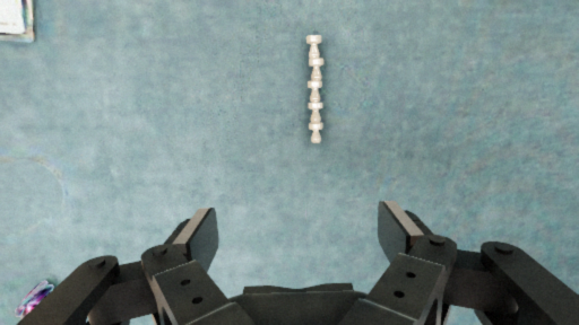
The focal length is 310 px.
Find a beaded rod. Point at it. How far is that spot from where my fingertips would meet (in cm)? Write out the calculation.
Where the fingertips would meet: at (296, 219), depth ≈ 15.5 cm
Beaded rod: at (313, 124), depth ≈ 24.7 cm
Forward = object depth - fingertip depth = 24.7 - 15.5 = 9.2 cm
Right of the fingertips ≈ 1.6 cm
Down from the fingertips ≈ -5.9 cm
Distance = sqrt(forward^2 + right^2 + down^2) = sqrt(9.2^2 + 1.6^2 + (-5.9)^2) = 11.0 cm
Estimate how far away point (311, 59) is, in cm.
23.5
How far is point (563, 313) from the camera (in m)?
0.072
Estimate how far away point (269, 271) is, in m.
0.299
